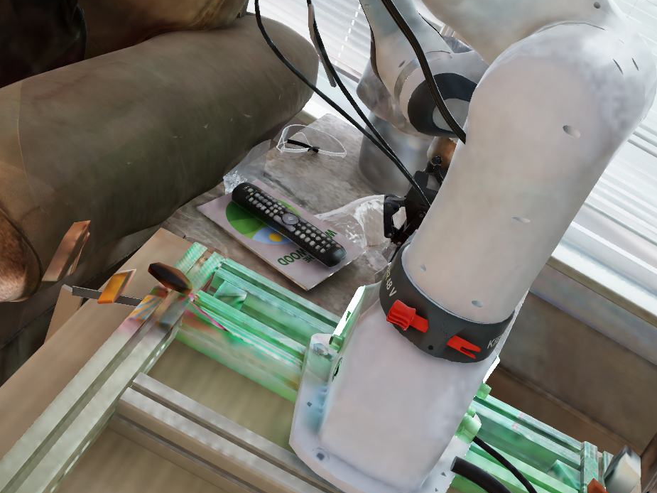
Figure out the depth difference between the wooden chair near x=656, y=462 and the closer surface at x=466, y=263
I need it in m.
0.56
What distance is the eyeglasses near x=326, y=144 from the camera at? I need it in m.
1.64
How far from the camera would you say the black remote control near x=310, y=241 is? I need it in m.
1.30
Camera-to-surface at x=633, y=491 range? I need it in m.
0.93
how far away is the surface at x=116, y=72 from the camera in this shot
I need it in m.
1.26
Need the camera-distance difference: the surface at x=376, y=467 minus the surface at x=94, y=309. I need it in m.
-0.12
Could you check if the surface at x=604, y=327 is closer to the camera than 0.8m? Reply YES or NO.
NO
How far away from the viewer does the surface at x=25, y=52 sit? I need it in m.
1.28
